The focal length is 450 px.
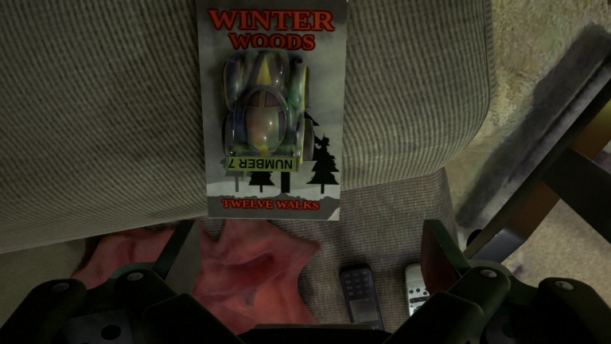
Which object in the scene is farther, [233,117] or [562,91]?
[562,91]

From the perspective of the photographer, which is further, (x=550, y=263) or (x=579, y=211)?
(x=550, y=263)

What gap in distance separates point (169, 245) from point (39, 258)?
59.7cm

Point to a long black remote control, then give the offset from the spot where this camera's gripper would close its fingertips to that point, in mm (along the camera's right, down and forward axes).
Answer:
(357, 275), offset (82, 143, 535)

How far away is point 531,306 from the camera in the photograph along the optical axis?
121 millimetres

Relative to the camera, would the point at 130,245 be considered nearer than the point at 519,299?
No

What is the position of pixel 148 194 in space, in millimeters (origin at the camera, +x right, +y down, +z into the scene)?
(-142, 20, 406)

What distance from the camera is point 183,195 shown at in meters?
0.42

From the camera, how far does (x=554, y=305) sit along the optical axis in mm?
116

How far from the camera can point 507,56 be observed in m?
1.00

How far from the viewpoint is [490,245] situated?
104.9 cm

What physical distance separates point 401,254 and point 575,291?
620 mm

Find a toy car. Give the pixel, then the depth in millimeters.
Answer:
(276,132), 290 millimeters

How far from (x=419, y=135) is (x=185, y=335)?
0.31 m

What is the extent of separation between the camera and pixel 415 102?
1.182 feet

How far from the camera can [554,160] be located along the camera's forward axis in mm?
964

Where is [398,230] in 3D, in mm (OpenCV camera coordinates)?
(147, 92, 709)

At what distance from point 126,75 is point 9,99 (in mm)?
98

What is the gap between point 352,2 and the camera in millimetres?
340
